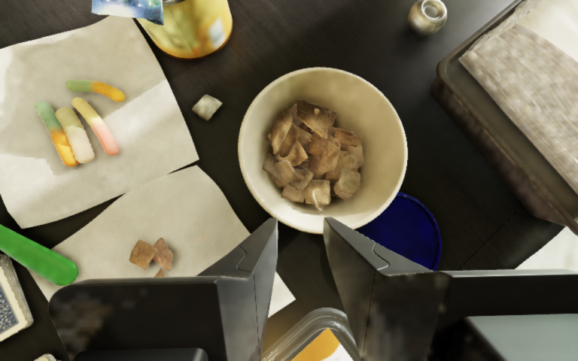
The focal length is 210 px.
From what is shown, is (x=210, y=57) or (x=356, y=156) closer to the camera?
(x=356, y=156)

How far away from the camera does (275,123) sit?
158mm

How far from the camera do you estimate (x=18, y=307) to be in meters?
0.17

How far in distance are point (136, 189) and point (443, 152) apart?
0.30 m

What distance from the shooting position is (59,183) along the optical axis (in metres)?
0.18

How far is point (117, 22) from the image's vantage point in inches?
7.81

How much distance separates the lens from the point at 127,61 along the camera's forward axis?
0.20 m

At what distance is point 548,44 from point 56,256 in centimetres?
39.7

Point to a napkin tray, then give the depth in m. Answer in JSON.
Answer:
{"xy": [473, 119], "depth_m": 0.183}

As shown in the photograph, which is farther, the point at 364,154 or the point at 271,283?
the point at 364,154

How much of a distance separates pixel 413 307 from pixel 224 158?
18.4 centimetres

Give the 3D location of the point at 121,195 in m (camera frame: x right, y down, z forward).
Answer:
(-0.152, 0.014, 0.188)

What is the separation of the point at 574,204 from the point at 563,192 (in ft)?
0.04

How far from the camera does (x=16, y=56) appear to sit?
0.19 metres

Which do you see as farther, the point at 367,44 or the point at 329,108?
the point at 367,44

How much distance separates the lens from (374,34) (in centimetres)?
22.3

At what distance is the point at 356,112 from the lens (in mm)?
165

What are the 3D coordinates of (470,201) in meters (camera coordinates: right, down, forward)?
(0.181, 0.021, 0.205)
